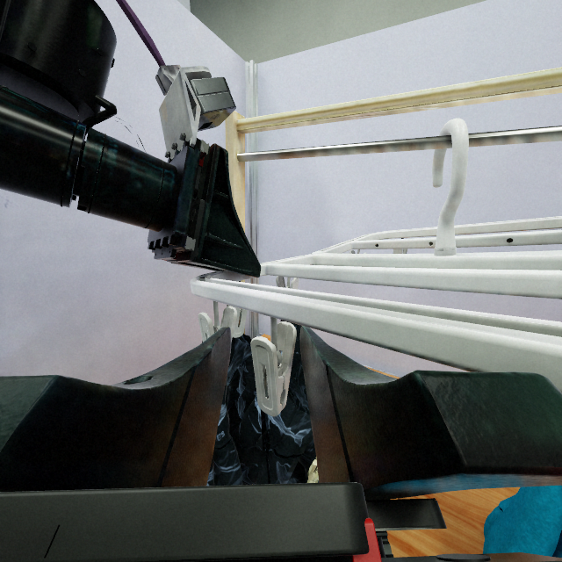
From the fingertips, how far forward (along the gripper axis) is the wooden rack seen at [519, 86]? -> Roughly 13.3 cm ahead of the tips.
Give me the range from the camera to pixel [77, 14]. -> The camera is 13.8 cm from pixel [77, 14].
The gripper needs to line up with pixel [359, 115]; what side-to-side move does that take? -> 8.7 cm right.
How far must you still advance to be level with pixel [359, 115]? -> It's 18.4 cm.
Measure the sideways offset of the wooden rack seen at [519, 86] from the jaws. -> I'd say 18.4 cm right.
